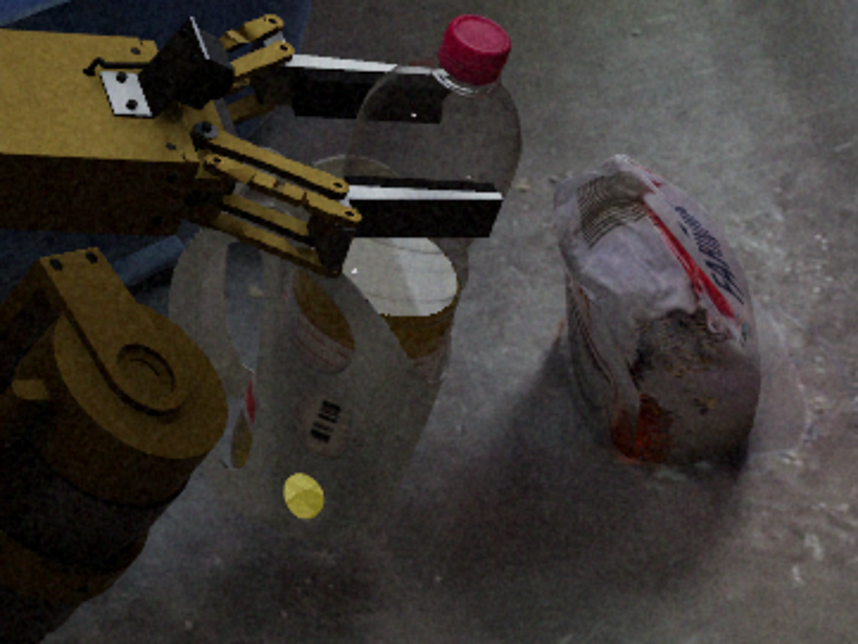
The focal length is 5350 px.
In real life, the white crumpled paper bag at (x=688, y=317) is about 0.14 m long.
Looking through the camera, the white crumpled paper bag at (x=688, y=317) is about 2.39 m away.
